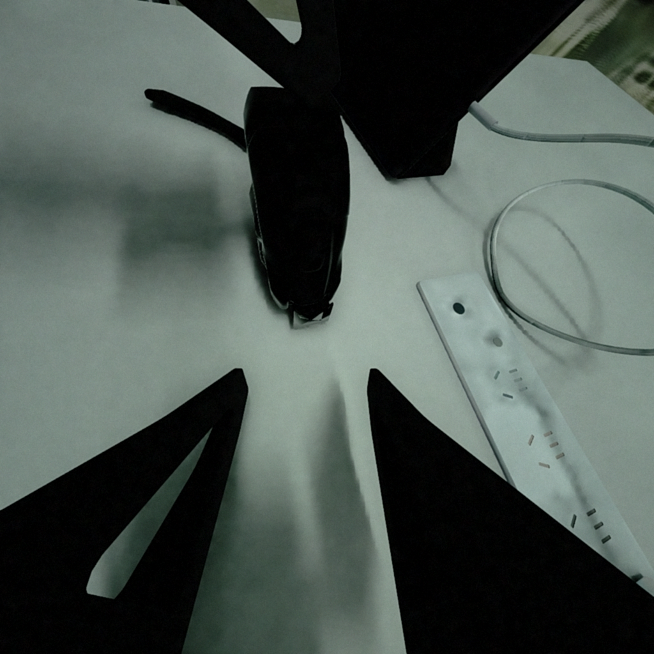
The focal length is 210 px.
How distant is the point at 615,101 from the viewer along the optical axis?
39.3 centimetres

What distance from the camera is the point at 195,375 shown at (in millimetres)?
121

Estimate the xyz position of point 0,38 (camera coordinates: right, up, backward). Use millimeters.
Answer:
(-307, 271, -200)

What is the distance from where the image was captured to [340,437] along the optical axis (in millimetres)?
120

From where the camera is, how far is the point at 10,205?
141 mm

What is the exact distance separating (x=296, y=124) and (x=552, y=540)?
126 mm

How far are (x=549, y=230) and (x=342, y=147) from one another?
26.2cm

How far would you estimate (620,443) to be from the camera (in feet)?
0.475

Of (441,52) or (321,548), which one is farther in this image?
(441,52)

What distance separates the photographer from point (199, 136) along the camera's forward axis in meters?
0.192

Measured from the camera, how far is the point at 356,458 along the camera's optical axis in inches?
4.63

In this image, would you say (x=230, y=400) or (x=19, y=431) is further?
(x=19, y=431)

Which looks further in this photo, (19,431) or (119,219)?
(119,219)

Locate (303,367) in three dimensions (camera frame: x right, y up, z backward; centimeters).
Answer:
(-1.5, -2.5, -13.1)

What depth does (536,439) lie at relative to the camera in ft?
0.437

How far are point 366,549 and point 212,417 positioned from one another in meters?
0.105

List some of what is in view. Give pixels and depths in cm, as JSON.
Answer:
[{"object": "white charging cable", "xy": [573, 339], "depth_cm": 14.5}]

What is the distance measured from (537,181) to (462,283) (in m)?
0.212
